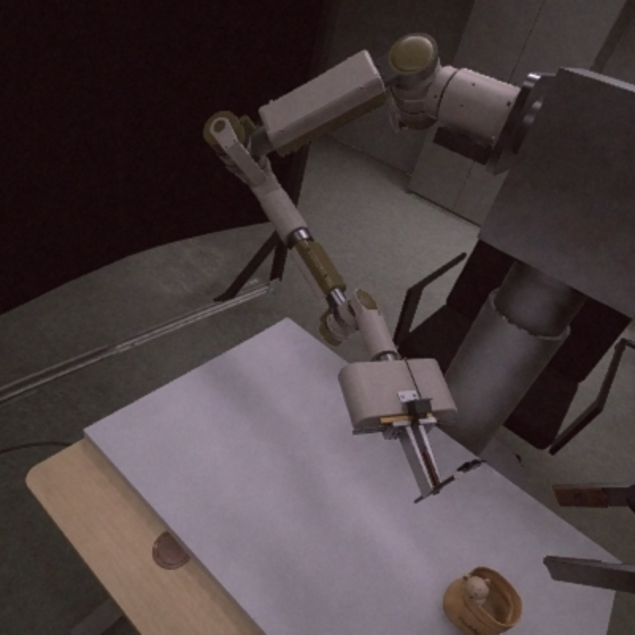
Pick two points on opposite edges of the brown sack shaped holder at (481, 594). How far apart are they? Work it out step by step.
Actual size: about 9.5 cm
Edges: (458, 628), (507, 579)
Apparent size = sqrt((507 - 458)^2 + (628 - 579)^2) = 69 px
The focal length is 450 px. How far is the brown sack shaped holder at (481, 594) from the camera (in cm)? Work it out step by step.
Depth = focal length * actual size / apparent size = 450 * 9.5 / 69 = 62.0 cm
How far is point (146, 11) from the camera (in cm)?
172.9
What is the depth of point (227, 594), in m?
0.61
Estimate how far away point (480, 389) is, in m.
0.90
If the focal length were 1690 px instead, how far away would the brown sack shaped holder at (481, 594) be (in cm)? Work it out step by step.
Depth = focal length * actual size / apparent size = 1690 * 9.5 / 69 = 232.7 cm
